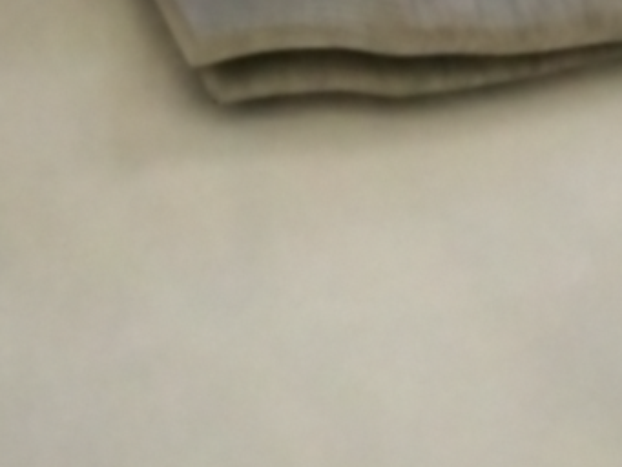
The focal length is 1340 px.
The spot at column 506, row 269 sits 36 cm from the camera.
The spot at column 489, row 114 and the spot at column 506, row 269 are 5 cm apart.
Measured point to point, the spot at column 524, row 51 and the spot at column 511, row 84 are 2 cm apart.
